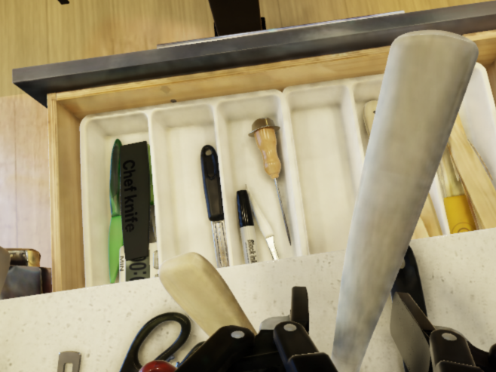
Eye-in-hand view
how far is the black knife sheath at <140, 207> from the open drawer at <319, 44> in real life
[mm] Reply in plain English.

320 mm

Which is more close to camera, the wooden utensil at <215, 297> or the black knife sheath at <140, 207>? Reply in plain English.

I'd say the wooden utensil.

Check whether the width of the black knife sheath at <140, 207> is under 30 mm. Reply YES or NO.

NO.

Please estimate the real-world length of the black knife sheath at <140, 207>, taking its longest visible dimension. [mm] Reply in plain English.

Somewhere around 171 mm.

